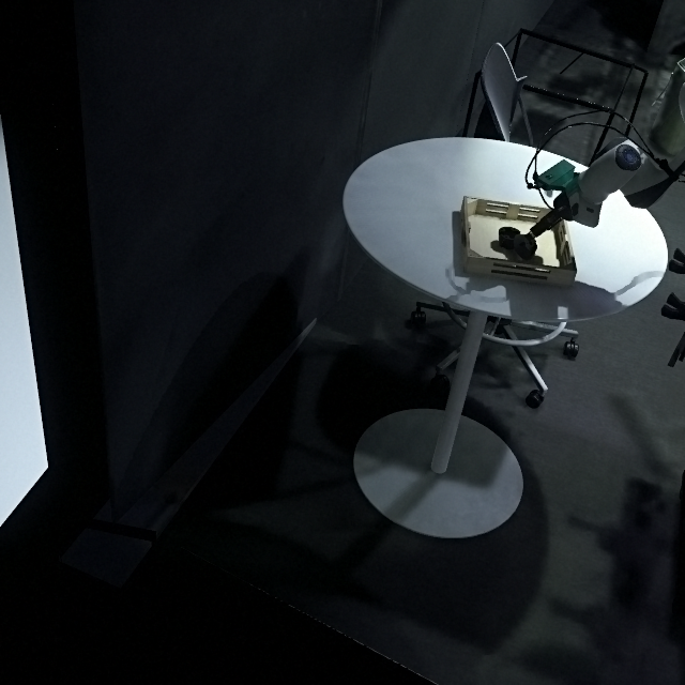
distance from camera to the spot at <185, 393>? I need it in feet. 9.9 ft
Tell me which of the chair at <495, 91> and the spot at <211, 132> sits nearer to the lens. The spot at <211, 132>
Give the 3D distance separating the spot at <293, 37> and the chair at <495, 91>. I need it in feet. 2.5 ft
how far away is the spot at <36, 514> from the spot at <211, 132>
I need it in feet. 4.4 ft
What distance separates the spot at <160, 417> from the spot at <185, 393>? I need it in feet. 0.4 ft
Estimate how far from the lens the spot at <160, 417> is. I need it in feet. 9.6 ft
